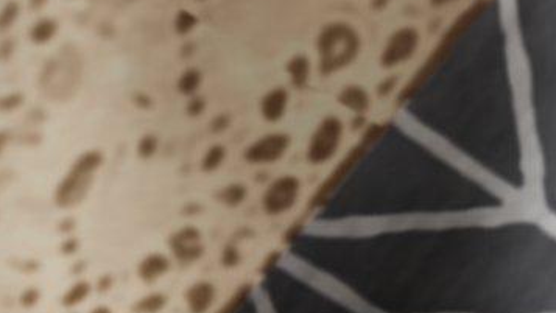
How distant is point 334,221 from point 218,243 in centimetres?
1.7

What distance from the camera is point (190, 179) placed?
13.5cm

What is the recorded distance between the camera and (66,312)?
14.5cm

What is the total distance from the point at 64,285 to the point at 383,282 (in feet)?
0.154

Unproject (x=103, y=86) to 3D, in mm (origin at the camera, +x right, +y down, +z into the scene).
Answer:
(-23, -9, 128)

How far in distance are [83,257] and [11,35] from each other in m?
0.035

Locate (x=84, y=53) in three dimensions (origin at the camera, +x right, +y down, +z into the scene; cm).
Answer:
(-2.5, -1.3, 12.6)

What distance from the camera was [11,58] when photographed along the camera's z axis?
0.126 metres

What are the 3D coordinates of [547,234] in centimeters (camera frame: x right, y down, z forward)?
(3.9, 1.1, 14.0)

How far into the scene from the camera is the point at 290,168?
134mm

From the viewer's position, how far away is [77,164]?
13.3cm

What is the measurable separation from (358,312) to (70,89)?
0.054 m

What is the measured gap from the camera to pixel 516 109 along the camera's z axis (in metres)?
0.131

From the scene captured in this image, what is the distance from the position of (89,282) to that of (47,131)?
2.5cm

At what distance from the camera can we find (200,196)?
13.6 cm

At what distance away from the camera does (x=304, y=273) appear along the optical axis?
0.466 feet

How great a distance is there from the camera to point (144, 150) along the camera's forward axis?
0.133 meters
